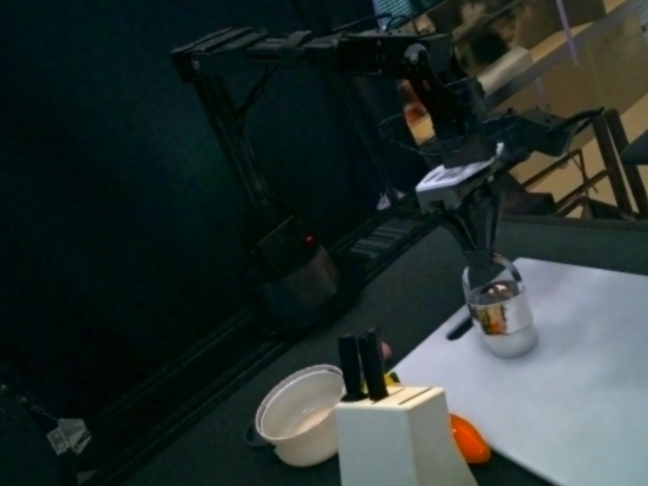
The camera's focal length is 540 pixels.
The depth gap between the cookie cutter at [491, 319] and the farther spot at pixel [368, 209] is 58.3 cm.
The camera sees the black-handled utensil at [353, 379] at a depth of 44.0 cm.
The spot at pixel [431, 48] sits 49.8 cm from the camera.
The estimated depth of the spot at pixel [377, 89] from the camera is 122.1 cm.
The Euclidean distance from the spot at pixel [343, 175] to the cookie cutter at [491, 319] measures 60.3 cm.
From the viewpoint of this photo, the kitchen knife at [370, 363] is 43.2 cm away.
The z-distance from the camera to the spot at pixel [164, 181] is 97.3 cm.
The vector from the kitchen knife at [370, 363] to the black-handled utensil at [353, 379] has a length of 2.1 cm.
